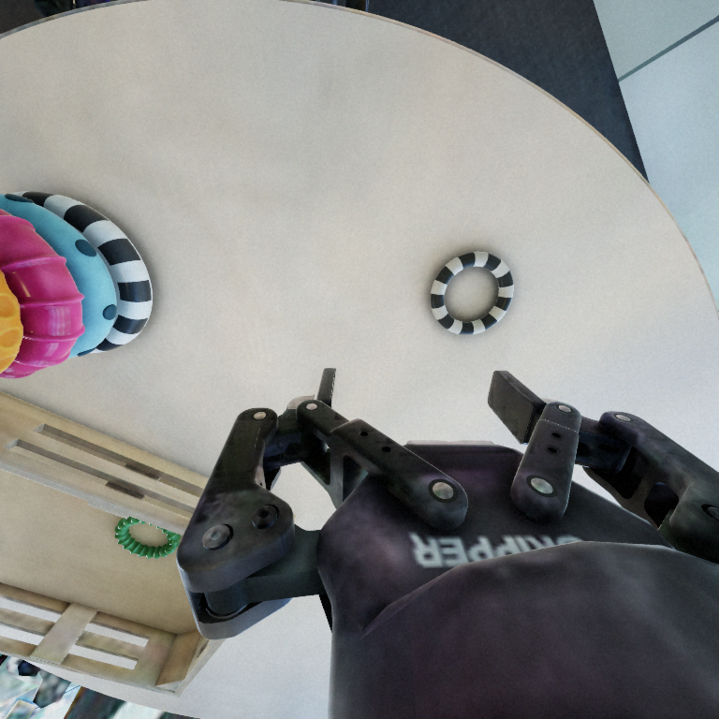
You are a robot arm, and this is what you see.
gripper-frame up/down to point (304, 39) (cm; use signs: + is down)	-18.0
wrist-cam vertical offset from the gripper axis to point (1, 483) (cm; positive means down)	14.5
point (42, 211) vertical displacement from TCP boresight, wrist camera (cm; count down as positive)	-8.9
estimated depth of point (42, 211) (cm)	15.9
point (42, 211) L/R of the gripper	left
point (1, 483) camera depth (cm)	27.9
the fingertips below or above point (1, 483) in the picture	above
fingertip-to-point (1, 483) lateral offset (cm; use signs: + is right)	-37.7
